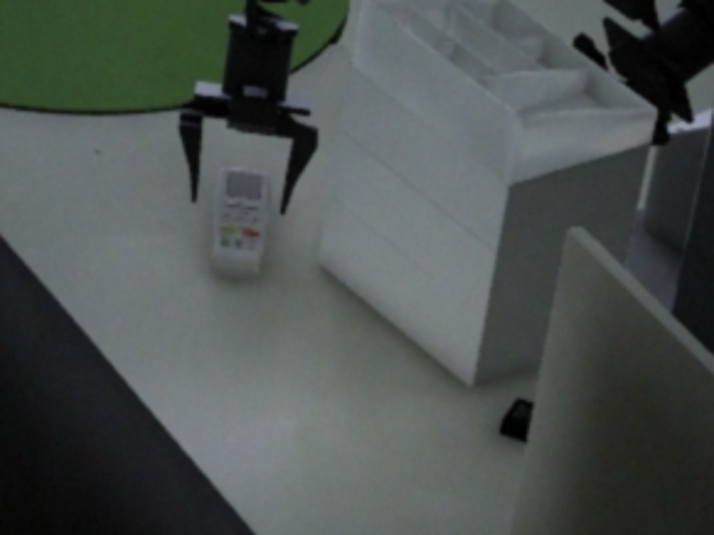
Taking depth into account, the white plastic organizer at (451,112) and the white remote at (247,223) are 28 cm apart.
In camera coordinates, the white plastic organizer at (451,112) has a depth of 379 cm.
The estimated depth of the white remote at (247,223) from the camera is 400 cm.
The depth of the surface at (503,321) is 384 cm.
